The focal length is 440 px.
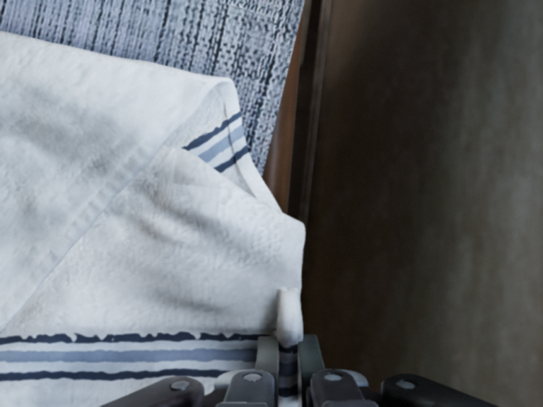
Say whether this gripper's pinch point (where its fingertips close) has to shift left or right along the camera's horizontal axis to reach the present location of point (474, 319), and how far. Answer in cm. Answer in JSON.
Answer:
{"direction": "right", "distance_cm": 7.4}

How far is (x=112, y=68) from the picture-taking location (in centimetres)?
15.4

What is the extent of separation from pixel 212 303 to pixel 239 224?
1.22 inches

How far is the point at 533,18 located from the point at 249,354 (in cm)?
15.7

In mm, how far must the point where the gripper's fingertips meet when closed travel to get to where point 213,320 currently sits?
31

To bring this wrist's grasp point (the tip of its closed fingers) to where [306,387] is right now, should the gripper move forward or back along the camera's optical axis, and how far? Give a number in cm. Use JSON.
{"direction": "back", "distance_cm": 3.7}

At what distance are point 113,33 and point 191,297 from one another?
102 mm

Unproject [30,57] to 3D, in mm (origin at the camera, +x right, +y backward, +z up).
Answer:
(-85, -153, 51)

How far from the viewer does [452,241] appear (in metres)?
0.196

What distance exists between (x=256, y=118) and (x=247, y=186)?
26 mm

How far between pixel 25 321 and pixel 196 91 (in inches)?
4.12

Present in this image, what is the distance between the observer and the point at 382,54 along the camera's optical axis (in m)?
0.354

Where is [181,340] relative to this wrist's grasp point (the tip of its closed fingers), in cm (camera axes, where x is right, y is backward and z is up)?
(-3.9, -0.1, 0.8)

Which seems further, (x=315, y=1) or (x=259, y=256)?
(x=315, y=1)

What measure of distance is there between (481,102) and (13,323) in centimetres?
20.3

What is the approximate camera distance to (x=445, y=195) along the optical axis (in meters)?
0.208

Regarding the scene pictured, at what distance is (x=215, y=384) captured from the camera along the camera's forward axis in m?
0.123

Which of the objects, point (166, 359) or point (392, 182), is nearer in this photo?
point (166, 359)

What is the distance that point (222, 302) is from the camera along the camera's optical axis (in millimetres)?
160

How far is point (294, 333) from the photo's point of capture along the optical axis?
149 mm

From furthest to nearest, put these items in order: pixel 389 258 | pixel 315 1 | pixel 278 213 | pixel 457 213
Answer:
1. pixel 315 1
2. pixel 389 258
3. pixel 457 213
4. pixel 278 213

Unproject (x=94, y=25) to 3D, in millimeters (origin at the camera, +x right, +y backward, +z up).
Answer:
(-66, -161, 66)

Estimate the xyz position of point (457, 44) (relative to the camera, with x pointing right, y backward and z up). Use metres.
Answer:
(0.091, -0.212, 0.077)

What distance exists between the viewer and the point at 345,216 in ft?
1.434

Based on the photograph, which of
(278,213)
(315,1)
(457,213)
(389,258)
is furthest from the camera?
(315,1)

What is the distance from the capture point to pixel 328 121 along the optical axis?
0.625 metres
